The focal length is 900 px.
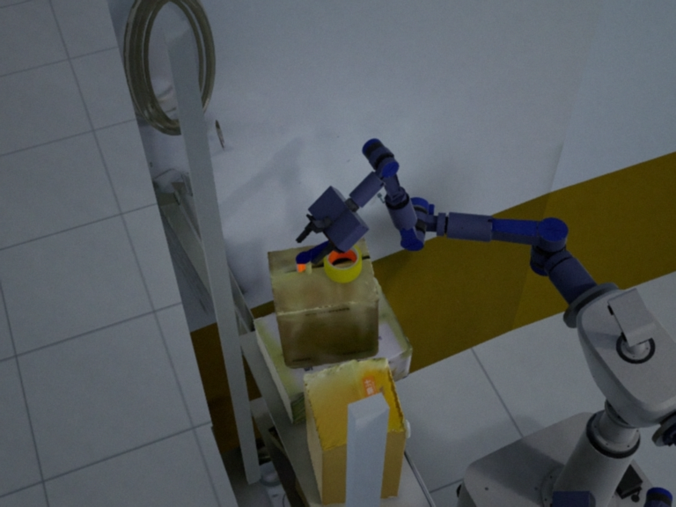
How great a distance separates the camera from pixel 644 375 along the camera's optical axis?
215.7 centimetres

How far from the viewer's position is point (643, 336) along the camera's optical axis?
202.1 cm

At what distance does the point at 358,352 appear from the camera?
241.4 cm

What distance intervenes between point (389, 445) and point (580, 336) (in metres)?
0.57

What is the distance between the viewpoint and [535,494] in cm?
307.7

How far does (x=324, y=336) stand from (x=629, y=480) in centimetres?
138.1

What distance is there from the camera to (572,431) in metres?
3.22

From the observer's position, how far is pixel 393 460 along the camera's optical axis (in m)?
2.21

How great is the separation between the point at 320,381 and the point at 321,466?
20.2 cm

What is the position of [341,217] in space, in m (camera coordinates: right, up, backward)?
(0.007, 0.086, -2.180)

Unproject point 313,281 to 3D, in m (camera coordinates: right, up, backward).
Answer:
(-0.061, -0.070, -2.262)

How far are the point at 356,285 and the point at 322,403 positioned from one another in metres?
0.31

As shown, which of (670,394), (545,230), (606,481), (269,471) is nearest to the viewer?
(670,394)

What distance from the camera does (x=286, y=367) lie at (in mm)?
2439

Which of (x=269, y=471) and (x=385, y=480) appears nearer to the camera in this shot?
(x=385, y=480)

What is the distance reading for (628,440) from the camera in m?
2.60

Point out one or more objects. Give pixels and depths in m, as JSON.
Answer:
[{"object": "brown cardboard box", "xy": [308, 306], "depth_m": 2.230}]
